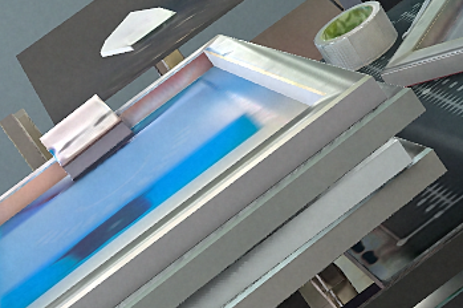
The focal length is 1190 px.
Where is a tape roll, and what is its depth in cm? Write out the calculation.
Location: (370, 21)
Edges: (323, 58), (388, 17)
Span in pixels = √((388 - 323)² + (58 - 17)²) = 77 px
Physical span ≈ 10.0 cm
Depth = focal length × physical span / span in pixels = 1190 × 10.0 / 77 = 154.5 cm
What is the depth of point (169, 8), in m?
2.419
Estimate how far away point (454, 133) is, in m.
1.229
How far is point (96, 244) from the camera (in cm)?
116.9
